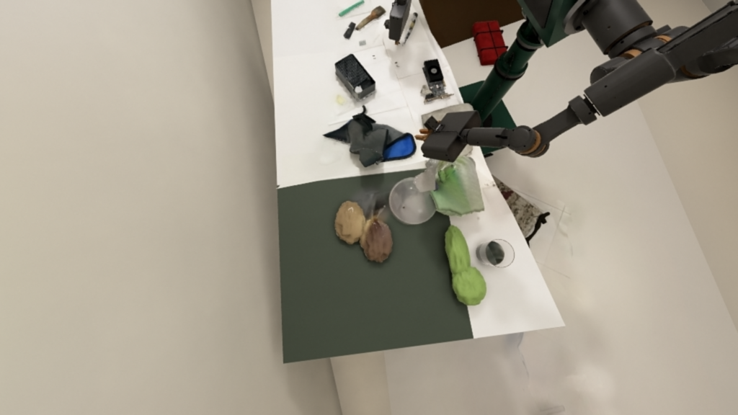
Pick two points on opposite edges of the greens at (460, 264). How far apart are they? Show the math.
Real span ≈ 23.6 cm
Edge pixels: (446, 232), (477, 304)
Apparent span = √((477 - 446)² + (304 - 232)²) = 78 px
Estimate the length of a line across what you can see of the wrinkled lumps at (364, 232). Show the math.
Real span ≈ 22.5 cm
Edge pixels: (337, 212), (391, 252)
Apparent span = √((391 - 337)² + (252 - 212)²) = 67 px
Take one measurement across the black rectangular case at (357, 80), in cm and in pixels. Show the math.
Real span ≈ 18.0 cm
Edge pixels: (340, 59), (369, 95)
Apparent span = √((369 - 340)² + (95 - 59)²) = 46 px
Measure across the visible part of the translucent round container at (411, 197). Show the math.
Real span ≈ 15.6 cm
Edge pixels: (399, 180), (421, 223)
Apparent span = √((421 - 399)² + (223 - 180)²) = 48 px
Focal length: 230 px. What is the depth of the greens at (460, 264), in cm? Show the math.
Distance = focal length · real span / apparent span = 230 · 23.6 / 78 = 69.6 cm
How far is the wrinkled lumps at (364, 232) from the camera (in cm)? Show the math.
Distance = focal length · real span / apparent span = 230 · 22.5 / 67 = 77.2 cm
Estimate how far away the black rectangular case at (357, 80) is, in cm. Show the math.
Distance = focal length · real span / apparent span = 230 · 18.0 / 46 = 90.0 cm
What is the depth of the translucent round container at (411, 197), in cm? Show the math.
Distance = focal length · real span / apparent span = 230 · 15.6 / 48 = 74.8 cm
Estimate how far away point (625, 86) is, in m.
0.375
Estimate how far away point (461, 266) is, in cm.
72.3
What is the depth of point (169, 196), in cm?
52.8
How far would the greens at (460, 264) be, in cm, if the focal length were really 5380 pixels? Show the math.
Distance = focal length · real span / apparent span = 5380 · 23.6 / 78 = 1627.8 cm
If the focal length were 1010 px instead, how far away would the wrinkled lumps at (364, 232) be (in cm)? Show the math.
Distance = focal length · real span / apparent span = 1010 · 22.5 / 67 = 339.2 cm
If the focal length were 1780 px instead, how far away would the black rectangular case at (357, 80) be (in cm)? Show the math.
Distance = focal length · real span / apparent span = 1780 · 18.0 / 46 = 696.5 cm
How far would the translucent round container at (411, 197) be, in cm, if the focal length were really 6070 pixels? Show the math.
Distance = focal length · real span / apparent span = 6070 · 15.6 / 48 = 1972.8 cm
